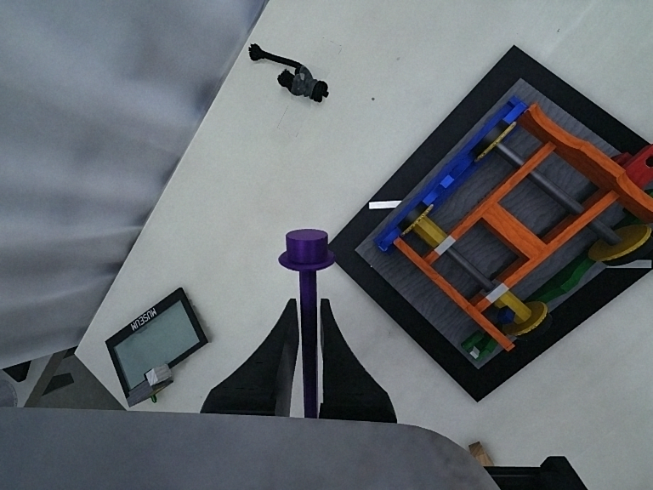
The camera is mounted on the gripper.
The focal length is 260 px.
> If the hand keeps moving straight where it points, how far until the fingertips are level with the wheel at (538, 318)? Answer in a sentence.
In the pointing direction, the distance still to close between the jaws and the wheel at (538, 318) is 0.060 m.
> What is the two-direction offset between the gripper axis and the carriage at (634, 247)? Answer in a sentence.
To center the carriage on the tool axis, the gripper moves 0.255 m right and 0.003 m up.
> gripper cam: up or down to line up with the wheel at (538, 318)? Answer in a sentence.
For pointing at the wheel at (538, 318), the required shift in the wrist image is down.
> Up or down in the image to point at the black framed glass panel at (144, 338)? Answer in a sentence.
In the wrist camera image, pointing straight at the black framed glass panel requires the gripper to move down.
> how far is the axle at (416, 218) off the gripper line vertically in the hand cam
Answer in a sentence.
The up/down move of the end effector in its own frame that lines it up with the axle at (416, 218) is 0.008 m up.
> With 0.07 m more along my pointing direction, would I still be short of the axle at (416, 218)? Answer yes or no.
Yes.
> Would the gripper have to move left or right to meet the axle at (416, 218)? Answer in a sentence.
The axle at (416, 218) lies to the gripper's right.
